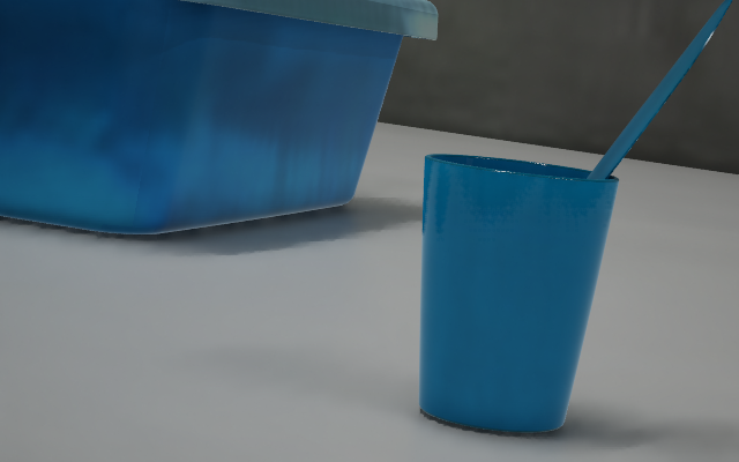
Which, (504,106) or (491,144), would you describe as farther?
(504,106)

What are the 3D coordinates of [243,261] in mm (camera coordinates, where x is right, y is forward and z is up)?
(-41, 559, -10)

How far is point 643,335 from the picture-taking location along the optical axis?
50.0 centimetres

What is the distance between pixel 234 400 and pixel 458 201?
62 millimetres

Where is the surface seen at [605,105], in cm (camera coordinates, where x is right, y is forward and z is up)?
(20.4, 147.1, 10.8)

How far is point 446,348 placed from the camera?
34.9cm

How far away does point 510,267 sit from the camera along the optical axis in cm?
34.1

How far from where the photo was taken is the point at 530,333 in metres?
0.344

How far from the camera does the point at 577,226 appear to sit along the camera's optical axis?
0.343m

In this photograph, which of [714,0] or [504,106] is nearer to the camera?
[714,0]

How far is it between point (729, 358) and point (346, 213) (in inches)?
11.67

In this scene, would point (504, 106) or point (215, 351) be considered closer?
point (215, 351)

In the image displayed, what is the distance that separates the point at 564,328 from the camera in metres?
0.347

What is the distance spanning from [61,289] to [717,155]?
102.6cm

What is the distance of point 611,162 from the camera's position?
353 mm

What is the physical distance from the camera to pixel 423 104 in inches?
61.82

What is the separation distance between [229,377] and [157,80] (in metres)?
0.213

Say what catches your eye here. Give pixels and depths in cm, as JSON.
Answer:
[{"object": "blue toy knife", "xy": [659, 96], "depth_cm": 35.4}, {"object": "blue cup", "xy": [507, 267], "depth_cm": 34.1}]
